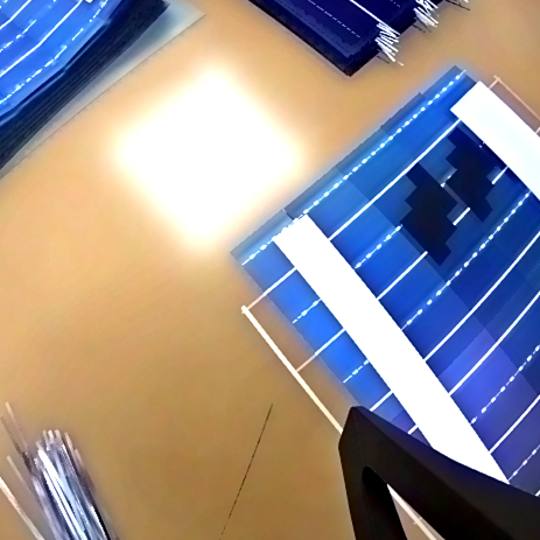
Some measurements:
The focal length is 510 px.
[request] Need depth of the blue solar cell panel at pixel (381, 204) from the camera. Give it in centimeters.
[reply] 24.4 cm, roughly.
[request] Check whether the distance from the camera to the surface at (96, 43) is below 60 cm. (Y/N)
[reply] Y.
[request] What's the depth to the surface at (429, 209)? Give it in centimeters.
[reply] I'd estimate 24.3 cm.
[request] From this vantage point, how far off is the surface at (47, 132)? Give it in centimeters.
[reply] Around 25.4 cm.
